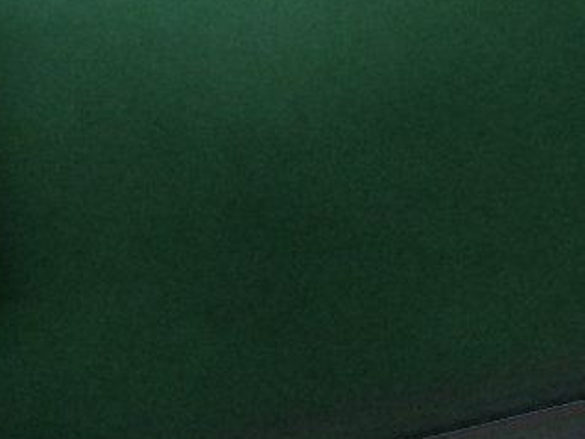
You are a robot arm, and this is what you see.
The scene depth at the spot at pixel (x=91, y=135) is 0.311 m.
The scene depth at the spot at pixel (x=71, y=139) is 0.311 m.
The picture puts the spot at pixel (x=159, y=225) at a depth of 0.304 m.
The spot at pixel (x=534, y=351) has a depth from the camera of 0.284 m.
